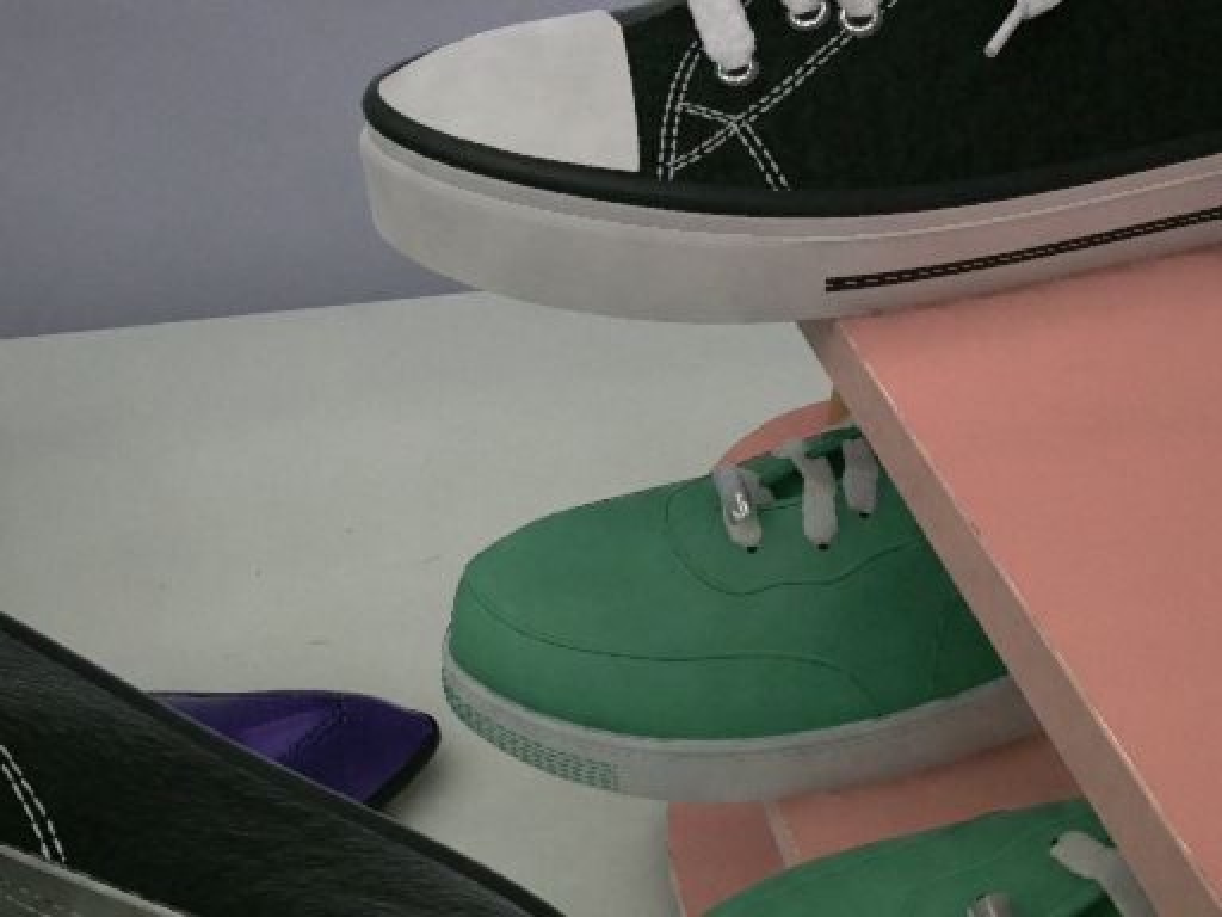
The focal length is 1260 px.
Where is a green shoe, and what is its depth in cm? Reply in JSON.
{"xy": [616, 684], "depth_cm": 34.6}
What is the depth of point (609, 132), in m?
0.242
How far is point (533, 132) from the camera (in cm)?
24.3
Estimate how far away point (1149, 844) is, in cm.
17.5
